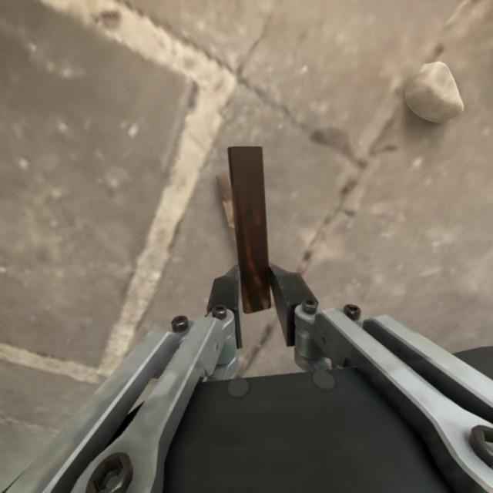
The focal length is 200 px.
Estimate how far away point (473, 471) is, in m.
0.026
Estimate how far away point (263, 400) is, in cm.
4.2
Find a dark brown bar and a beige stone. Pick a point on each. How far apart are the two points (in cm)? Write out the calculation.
Dark brown bar: pixel (253, 197), depth: about 11.6 cm
Beige stone: pixel (441, 96), depth: about 15.8 cm
Difference across the image: about 17.3 cm
Depth difference = 15.8 - 11.6 = 4.2 cm
Straight-line distance = sqrt(difference across the image^2 + depth difference^2) = sqrt(17.3^2 + 4.2^2) = 17.8 cm
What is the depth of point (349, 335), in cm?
5.0
